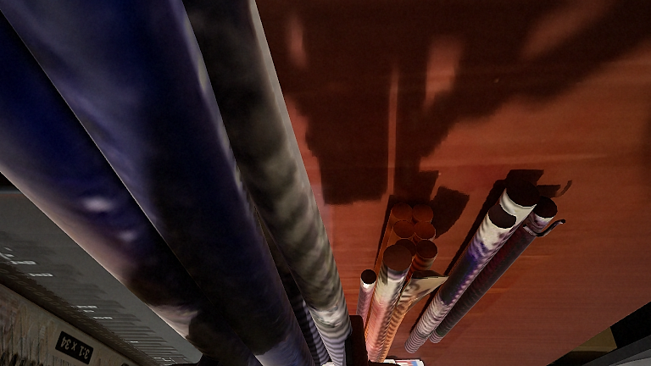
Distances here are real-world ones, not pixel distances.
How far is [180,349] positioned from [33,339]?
115 millimetres

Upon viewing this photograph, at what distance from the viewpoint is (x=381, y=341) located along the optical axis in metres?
0.279

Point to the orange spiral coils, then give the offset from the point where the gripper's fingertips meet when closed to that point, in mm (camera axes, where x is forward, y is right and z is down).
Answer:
[400, 263], offset (27, 44, -23)

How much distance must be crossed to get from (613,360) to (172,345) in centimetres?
48.6

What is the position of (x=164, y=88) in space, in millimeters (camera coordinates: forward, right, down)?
(45, -17, -10)

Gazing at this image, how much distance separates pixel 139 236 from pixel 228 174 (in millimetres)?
19

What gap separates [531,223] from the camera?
8.44 inches

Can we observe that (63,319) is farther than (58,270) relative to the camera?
Yes

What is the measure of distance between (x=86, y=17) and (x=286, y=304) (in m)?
0.088

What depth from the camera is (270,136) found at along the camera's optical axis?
0.200 ft

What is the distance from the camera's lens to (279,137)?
0.205 feet

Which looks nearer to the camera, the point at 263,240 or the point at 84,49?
the point at 84,49

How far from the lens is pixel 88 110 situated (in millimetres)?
45

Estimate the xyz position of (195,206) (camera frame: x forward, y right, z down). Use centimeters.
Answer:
(6.1, -1.8, 0.3)

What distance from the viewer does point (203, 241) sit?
68 mm

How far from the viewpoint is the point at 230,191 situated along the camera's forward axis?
6.4cm

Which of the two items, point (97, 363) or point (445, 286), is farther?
point (97, 363)

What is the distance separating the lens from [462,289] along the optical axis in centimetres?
27.2
